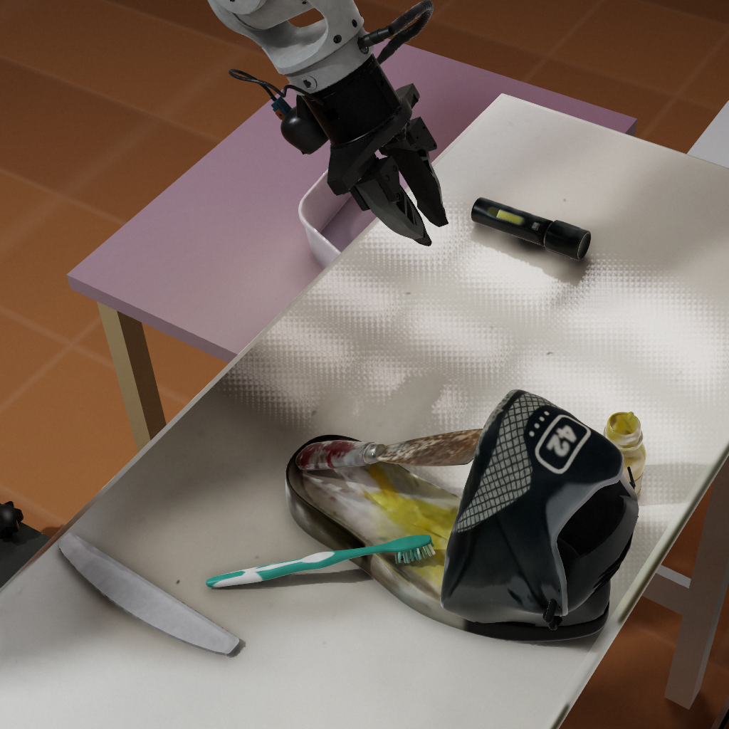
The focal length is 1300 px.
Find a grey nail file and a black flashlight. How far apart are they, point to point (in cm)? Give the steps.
Grey nail file: at (142, 602), depth ≈ 101.8 cm
Black flashlight: at (553, 238), depth ≈ 125.8 cm
Difference across the image ≈ 47.0 cm
Depth difference = 125.8 − 101.8 = 24.0 cm
Total distance = √(difference across the image² + depth difference²) = √(47.0² + 24.0²) = 52.8 cm
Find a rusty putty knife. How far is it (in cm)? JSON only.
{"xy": [327, 455], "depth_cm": 103.1}
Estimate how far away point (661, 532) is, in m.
1.045
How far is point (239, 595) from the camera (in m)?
1.023
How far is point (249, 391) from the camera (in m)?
1.173
